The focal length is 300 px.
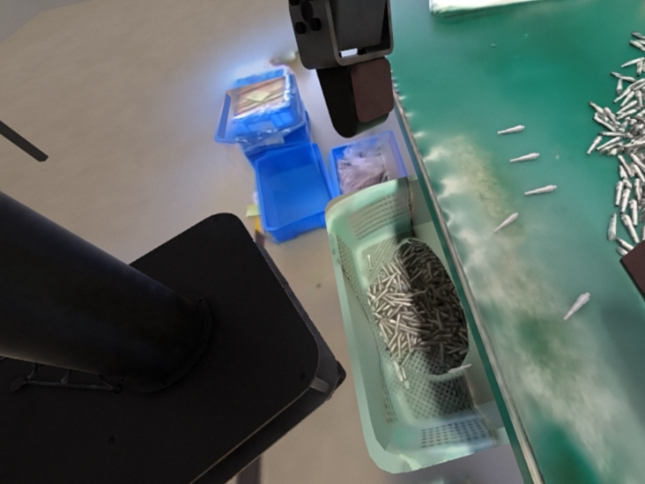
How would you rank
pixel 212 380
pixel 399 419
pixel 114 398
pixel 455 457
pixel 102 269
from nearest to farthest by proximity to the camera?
pixel 455 457, pixel 399 419, pixel 102 269, pixel 212 380, pixel 114 398

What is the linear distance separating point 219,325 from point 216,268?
14.6cm

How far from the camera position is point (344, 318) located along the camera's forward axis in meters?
0.301

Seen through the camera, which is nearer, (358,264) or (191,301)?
(358,264)

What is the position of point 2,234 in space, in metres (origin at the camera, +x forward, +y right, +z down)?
(0.382, -0.329, -0.008)

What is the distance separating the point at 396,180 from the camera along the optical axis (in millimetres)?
381

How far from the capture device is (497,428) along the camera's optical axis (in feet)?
0.698

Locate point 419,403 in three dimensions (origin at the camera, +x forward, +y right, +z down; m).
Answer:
(0.298, 0.106, 0.169)

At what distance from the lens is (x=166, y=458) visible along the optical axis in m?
0.554

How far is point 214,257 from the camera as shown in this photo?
0.774m

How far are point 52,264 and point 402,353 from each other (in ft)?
1.411

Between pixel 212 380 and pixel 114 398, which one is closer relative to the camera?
pixel 212 380

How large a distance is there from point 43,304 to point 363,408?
40.1 centimetres

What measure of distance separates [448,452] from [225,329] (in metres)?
0.526

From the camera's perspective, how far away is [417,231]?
1.347 feet

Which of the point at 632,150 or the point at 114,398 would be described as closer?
the point at 632,150

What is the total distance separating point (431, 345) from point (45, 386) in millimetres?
795

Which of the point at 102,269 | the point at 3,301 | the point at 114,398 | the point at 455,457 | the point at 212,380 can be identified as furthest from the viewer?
the point at 114,398

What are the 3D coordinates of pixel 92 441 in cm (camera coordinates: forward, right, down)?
(61.3, -39.6, 35.8)

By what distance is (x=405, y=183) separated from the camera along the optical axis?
375mm

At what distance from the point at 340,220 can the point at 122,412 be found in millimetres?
566

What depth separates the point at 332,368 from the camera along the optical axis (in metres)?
0.686

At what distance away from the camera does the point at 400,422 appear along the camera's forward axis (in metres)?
0.293
